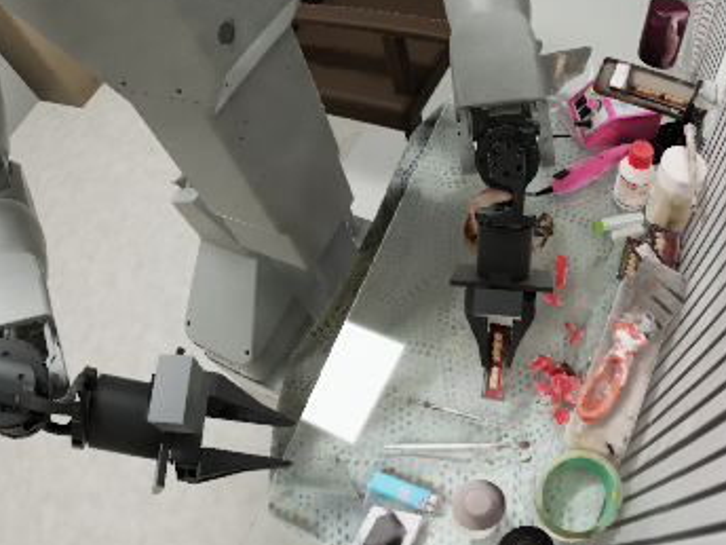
distant one of the spot at pixel <471, 282>, the spot at pixel <469, 527>: the spot at pixel <471, 282>
camera range to the tooth card @ <497, 360>: 23.7in
the spot at pixel <300, 222> distance from lens: 34.9in
the spot at pixel <465, 11> depth from viewpoint: 22.6in
sensor-to-spot at pixel <556, 419> distance: 23.0in
the spot at pixel <138, 83> depth from viewpoint: 25.0in
measured distance the spot at pixel <471, 282> to the tooth card @ <497, 360>: 4.1in
